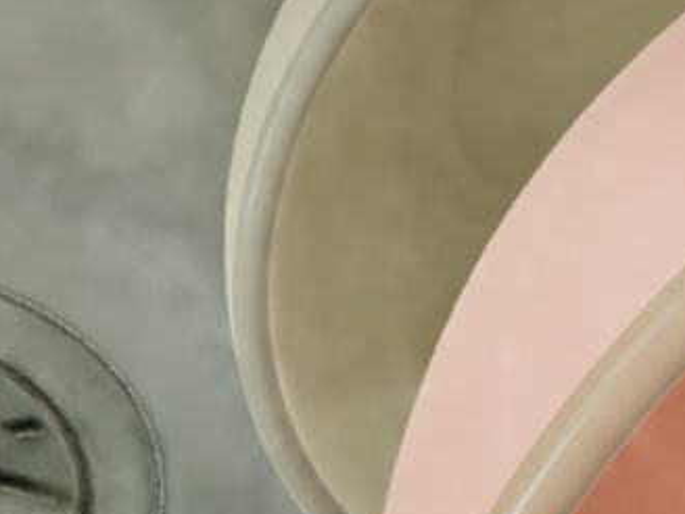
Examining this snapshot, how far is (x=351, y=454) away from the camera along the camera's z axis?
0.232m

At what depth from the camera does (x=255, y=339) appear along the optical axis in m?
0.193

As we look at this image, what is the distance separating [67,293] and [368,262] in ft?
0.204

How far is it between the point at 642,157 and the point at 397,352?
16.3cm

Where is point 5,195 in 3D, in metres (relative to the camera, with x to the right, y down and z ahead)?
(-0.061, -0.011, 0.263)

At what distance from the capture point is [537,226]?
104mm

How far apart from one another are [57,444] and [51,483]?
0.038 ft

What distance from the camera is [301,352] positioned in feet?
0.749

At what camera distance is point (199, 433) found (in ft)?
0.981

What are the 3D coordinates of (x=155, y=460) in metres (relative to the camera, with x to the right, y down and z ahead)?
(-0.039, 0.043, 0.301)

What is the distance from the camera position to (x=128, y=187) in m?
0.265

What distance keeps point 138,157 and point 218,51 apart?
2.5 cm

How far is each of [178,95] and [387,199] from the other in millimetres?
42

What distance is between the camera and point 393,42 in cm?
24.8

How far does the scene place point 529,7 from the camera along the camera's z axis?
25.6cm

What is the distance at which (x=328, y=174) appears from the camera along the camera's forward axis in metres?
0.242

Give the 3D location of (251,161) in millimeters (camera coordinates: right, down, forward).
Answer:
(-12, -12, 182)
